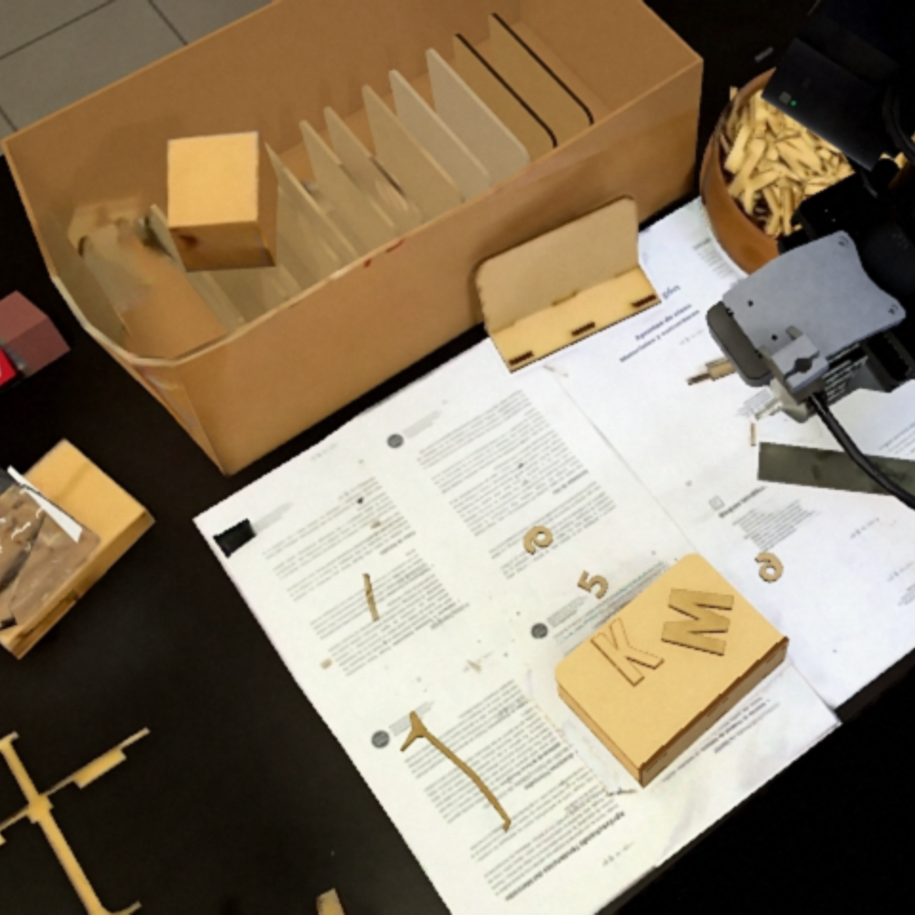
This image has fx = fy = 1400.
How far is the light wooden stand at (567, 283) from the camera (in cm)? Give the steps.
True size: about 10.2 cm
Opposite edges: (484, 321), (638, 252)
Size in the image = sqrt((638 - 484)^2 + (321 - 252)^2) = 169 px
Distance from the camera = focal length * true size / size in the image = 1400 * 10.2 / 169 = 84.5 cm
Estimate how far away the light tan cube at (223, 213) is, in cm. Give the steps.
True size: about 7.1 cm
Opposite edges: (223, 133), (223, 270)
Size in the image = 270 - 133 = 137 px
Distance from the camera = focal length * true size / size in the image = 1400 * 7.1 / 137 = 72.6 cm
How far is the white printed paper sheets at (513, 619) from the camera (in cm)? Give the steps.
True size: about 29.5 cm
Opposite edges: (371, 408), (672, 855)
Size in the image = sqrt((672 - 371)^2 + (855 - 408)^2) = 539 px
Distance from the camera = focal length * true size / size in the image = 1400 * 29.5 / 539 = 76.6 cm
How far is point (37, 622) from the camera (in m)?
0.719
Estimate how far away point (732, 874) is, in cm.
98.1
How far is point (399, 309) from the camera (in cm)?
75.1
